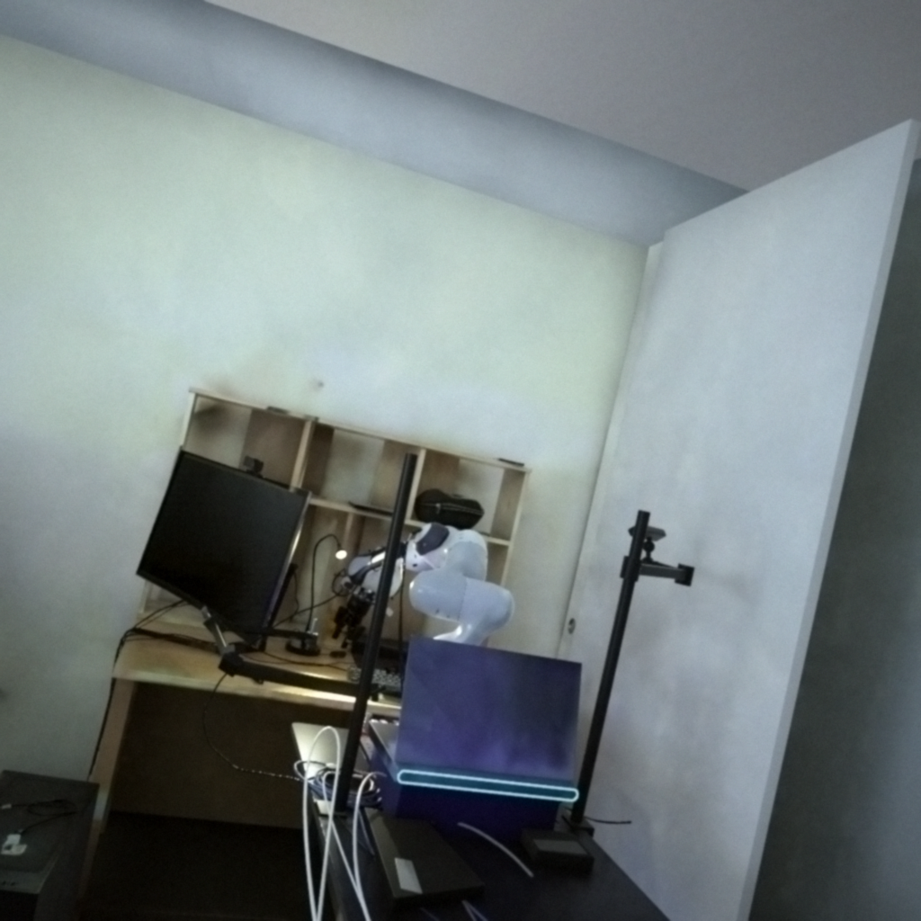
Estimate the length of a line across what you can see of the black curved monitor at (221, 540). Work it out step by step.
Actual span ≈ 47.8 cm
Opposite edges: (156, 517), (297, 568)
Span in the image = √((297 - 156)² + (568 - 517)²) = 150 px
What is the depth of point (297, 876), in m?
2.808
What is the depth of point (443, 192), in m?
3.206
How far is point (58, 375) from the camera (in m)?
2.851
